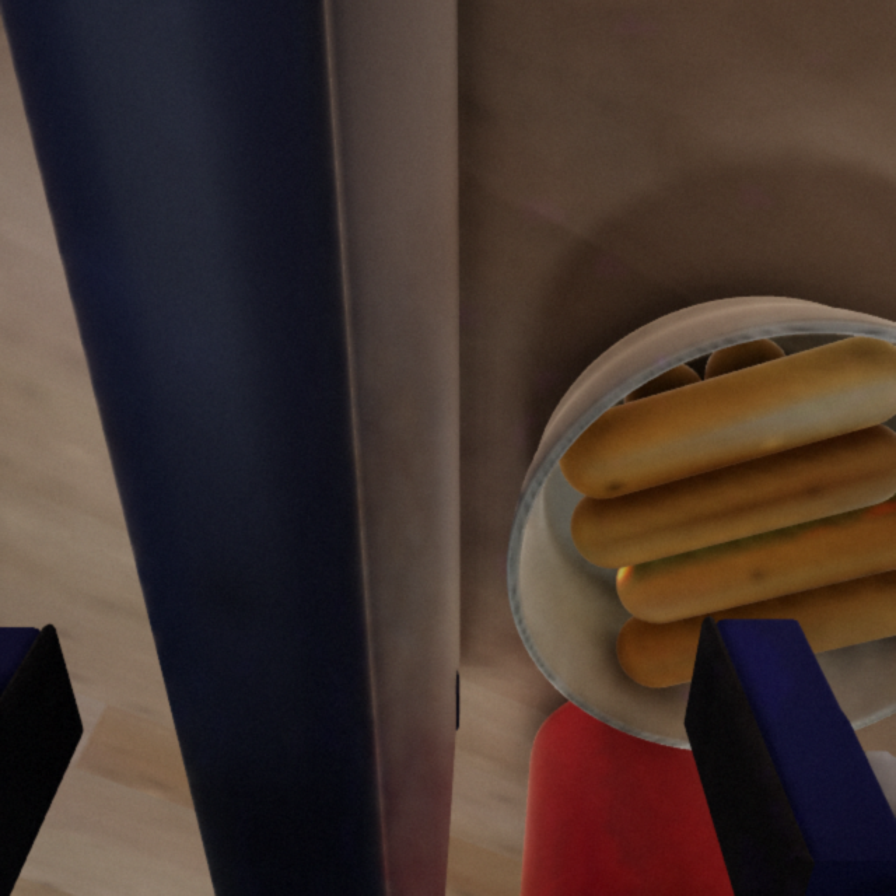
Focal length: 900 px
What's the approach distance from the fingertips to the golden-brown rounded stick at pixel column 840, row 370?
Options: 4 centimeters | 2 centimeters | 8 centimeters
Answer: 8 centimeters
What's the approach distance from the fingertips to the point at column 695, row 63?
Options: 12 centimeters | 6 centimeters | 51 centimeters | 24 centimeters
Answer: 12 centimeters
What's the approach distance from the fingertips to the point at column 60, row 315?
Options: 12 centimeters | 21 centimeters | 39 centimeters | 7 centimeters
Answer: 12 centimeters
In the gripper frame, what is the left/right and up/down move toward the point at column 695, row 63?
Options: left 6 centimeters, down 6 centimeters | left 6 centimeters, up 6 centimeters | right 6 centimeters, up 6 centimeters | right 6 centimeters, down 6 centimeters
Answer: right 6 centimeters, up 6 centimeters
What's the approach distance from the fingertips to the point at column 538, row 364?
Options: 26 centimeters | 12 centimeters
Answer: 12 centimeters
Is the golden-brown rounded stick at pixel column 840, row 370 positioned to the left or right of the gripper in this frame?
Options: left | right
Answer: right
